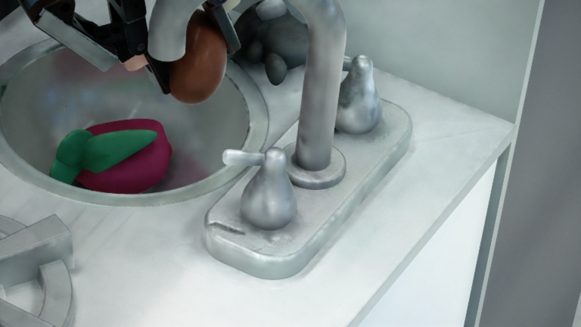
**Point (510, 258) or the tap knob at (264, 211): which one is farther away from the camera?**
point (510, 258)

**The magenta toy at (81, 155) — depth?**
approx. 109.8 centimetres

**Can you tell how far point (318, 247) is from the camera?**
approx. 102.1 centimetres

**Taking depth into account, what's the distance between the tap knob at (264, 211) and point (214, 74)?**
approx. 9.1 centimetres

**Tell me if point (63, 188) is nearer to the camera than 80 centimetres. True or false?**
false

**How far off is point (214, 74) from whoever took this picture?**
approx. 104.8 centimetres

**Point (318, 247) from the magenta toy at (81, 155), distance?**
approx. 16.1 centimetres

